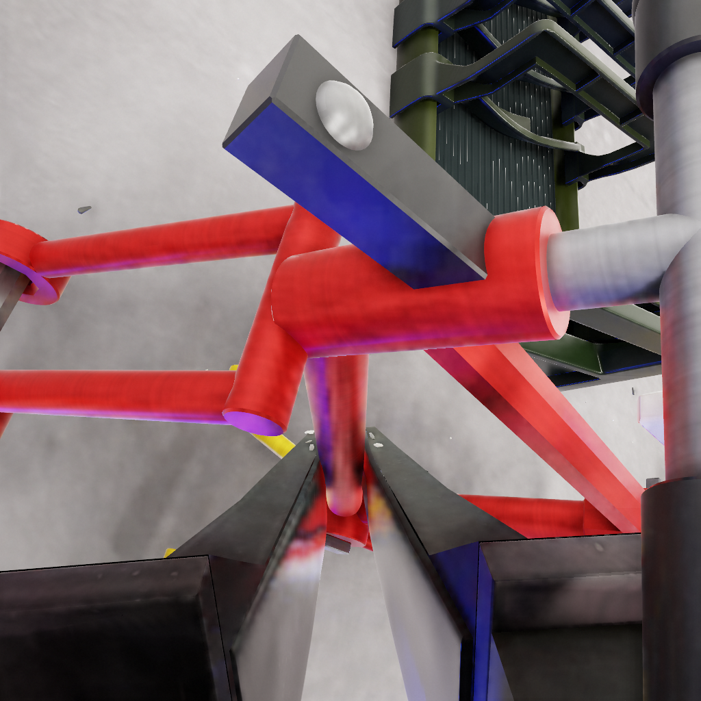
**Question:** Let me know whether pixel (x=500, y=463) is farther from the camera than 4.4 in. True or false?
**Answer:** true

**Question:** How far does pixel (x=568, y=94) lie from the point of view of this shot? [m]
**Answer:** 0.310 m or so.

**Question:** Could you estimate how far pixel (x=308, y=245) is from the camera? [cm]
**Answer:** The camera is 6.7 cm from pixel (x=308, y=245).

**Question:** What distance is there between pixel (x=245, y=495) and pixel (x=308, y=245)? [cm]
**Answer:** 4.9 cm or so.

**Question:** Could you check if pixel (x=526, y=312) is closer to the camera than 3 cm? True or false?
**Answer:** false

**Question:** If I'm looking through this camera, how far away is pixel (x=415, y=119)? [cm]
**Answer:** 24.5 cm or so.

